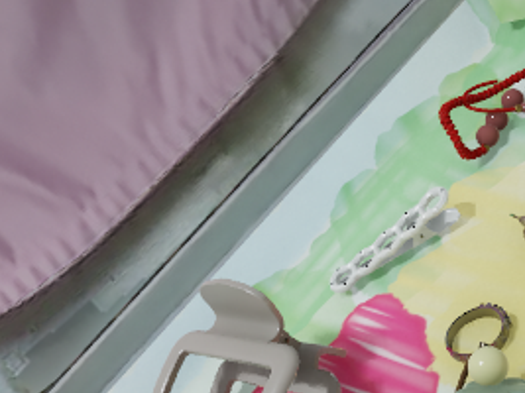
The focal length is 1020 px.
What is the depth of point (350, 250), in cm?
40.2
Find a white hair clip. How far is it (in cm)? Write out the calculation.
Pixel: (431, 226)
Opposite edges: (330, 281), (448, 202)
Span in the image = √((448 − 330)² + (281 − 202)²) = 142 px
True span ≈ 5.3 cm
Distance from the camera = focal length × true span ÷ span in the image = 1020 × 5.3 ÷ 142 = 38.1 cm
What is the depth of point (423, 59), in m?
0.439
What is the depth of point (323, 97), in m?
0.428
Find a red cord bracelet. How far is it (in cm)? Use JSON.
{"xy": [498, 114], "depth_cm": 39.2}
